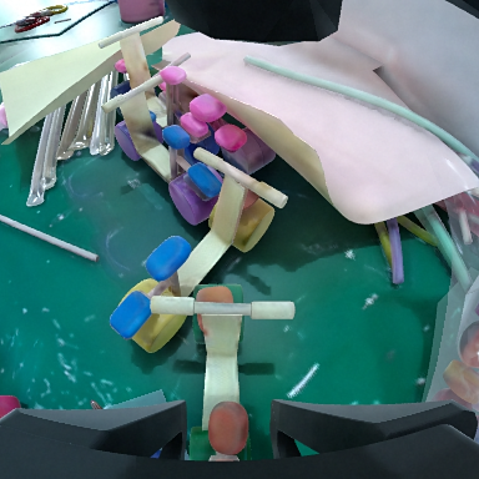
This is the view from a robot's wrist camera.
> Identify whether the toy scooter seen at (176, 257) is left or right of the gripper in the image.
left
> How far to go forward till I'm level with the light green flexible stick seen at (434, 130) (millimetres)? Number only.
79
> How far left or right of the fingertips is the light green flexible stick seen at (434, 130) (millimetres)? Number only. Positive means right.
170
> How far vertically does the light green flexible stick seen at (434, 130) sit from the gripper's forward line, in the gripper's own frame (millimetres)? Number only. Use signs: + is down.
-161
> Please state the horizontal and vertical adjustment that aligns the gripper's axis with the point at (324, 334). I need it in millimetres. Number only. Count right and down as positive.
[59, -15]
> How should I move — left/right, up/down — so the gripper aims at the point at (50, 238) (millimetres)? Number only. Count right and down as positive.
[-123, -74]
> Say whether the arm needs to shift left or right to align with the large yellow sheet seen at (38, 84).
left
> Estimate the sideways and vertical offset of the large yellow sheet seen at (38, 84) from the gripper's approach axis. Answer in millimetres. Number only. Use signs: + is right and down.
[-207, -253]
